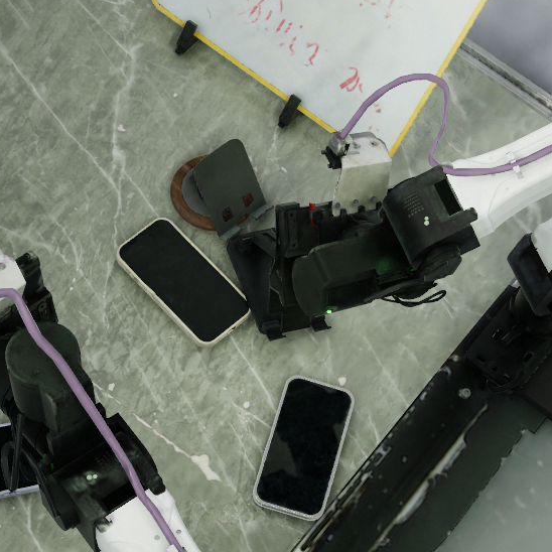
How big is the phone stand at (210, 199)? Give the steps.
Physical size ≈ 9.4 cm
Opposite edges: (179, 215), (255, 177)
Apparent size = √((255 − 179)² + (215 − 177)²) = 85 px
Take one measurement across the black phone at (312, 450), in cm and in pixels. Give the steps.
Physical size ≈ 7.6 cm
Opposite edges: (269, 437), (339, 458)
Apparent size = √((339 − 269)² + (458 − 437)²) = 73 px
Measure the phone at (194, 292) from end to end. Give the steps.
Physical size ≈ 15.3 cm
Opposite edges: (137, 233), (231, 331)
Apparent size = √((231 − 137)² + (331 − 233)²) = 136 px
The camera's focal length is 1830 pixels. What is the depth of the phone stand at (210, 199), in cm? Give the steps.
Depth = focal length × physical size ÷ apparent size = 1830 × 9.4 ÷ 85 = 202.4 cm
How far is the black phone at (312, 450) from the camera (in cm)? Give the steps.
Depth = focal length × physical size ÷ apparent size = 1830 × 7.6 ÷ 73 = 190.5 cm
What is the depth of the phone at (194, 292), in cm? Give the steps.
Depth = focal length × physical size ÷ apparent size = 1830 × 15.3 ÷ 136 = 205.9 cm
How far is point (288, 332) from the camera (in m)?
1.97
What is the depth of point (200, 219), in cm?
201.1
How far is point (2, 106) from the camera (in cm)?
205.8
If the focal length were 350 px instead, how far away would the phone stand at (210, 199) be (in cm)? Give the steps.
Depth = focal length × physical size ÷ apparent size = 350 × 9.4 ÷ 85 = 38.7 cm
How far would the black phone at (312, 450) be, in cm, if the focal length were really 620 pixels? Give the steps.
Depth = focal length × physical size ÷ apparent size = 620 × 7.6 ÷ 73 = 64.5 cm
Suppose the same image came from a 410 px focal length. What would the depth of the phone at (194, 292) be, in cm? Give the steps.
Depth = focal length × physical size ÷ apparent size = 410 × 15.3 ÷ 136 = 46.1 cm
